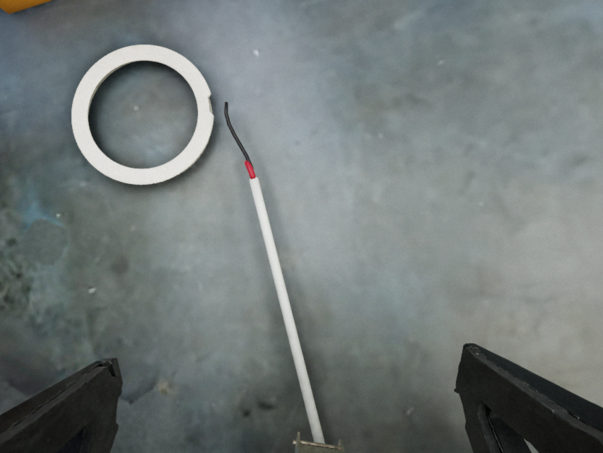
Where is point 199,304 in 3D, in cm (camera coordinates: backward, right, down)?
(-20.7, -6.2, 4.8)

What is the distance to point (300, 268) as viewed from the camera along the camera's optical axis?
20.8 centimetres

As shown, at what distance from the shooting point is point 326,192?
21.0cm

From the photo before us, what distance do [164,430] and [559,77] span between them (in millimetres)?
329

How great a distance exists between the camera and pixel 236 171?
0.693ft

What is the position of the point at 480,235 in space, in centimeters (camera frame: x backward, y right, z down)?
(-20.9, 11.1, 0.6)

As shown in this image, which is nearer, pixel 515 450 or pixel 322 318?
pixel 515 450

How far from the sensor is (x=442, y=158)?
0.693 feet

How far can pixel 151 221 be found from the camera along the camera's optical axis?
0.210 m

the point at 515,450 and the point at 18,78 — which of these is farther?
the point at 18,78

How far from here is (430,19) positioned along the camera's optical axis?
0.707 ft

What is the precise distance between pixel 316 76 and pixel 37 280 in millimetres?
215

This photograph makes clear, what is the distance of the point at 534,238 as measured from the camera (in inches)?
8.21

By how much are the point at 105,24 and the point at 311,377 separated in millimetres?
257

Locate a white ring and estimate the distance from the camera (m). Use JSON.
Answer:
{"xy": [83, 105], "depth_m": 0.203}

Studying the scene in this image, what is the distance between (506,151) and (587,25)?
97mm

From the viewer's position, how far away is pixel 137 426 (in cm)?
20.4
